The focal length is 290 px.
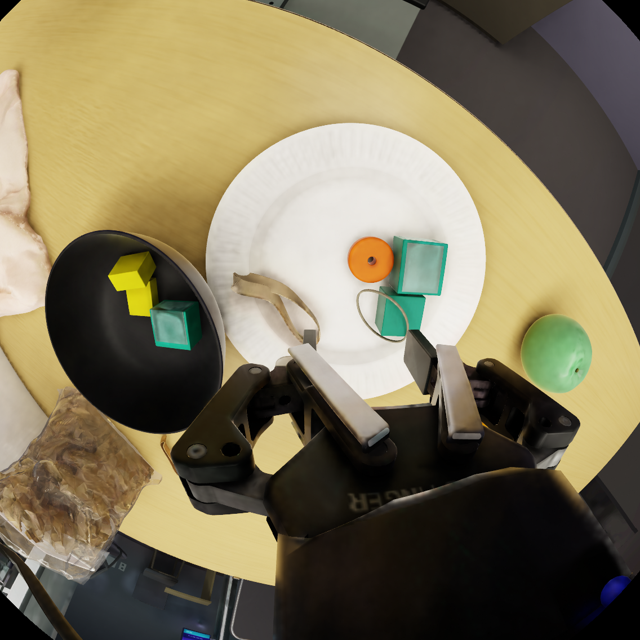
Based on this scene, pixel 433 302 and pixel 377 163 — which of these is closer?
pixel 377 163

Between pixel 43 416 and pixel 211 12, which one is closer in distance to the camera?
pixel 211 12

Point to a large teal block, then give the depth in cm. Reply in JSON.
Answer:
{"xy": [407, 271], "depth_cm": 20.3}

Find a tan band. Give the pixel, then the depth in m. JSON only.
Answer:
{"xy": [265, 286], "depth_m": 0.219}

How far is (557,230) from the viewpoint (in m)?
0.218

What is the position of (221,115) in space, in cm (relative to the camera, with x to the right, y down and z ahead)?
(-7.7, -16.0, 17.9)

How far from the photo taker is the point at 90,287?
206 mm

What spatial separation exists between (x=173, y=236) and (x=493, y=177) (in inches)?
11.10

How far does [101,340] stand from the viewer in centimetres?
22.8

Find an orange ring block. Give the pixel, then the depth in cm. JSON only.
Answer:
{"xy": [361, 254], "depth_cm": 21.3}

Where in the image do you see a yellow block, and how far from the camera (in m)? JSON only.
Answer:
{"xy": [131, 266], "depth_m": 0.190}

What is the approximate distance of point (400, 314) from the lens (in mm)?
216

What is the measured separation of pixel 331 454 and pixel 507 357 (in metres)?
0.279

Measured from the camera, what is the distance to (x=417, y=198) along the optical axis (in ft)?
0.665

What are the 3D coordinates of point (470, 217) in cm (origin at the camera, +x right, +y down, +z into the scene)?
(12.0, -8.0, 19.9)

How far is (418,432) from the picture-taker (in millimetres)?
84

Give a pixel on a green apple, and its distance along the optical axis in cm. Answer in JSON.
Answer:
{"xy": [550, 361], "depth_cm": 20.9}

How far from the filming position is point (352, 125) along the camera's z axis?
171 mm

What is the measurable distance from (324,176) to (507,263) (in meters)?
0.185

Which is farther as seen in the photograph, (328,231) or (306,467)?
(328,231)

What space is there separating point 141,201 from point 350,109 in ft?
0.620

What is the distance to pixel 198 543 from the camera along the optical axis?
424mm
